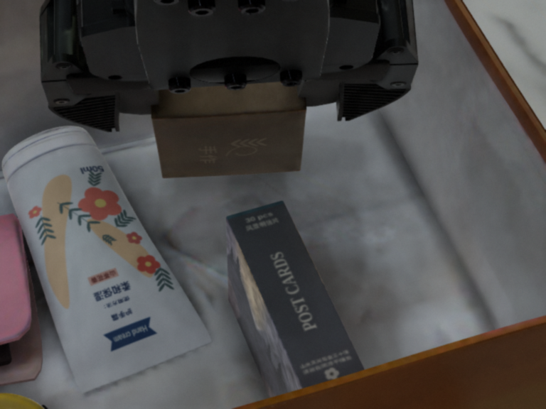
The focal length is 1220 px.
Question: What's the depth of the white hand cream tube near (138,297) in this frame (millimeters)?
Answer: Around 488 millimetres

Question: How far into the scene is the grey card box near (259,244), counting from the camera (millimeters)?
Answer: Around 450 millimetres

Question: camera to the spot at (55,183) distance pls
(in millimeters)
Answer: Around 501 millimetres

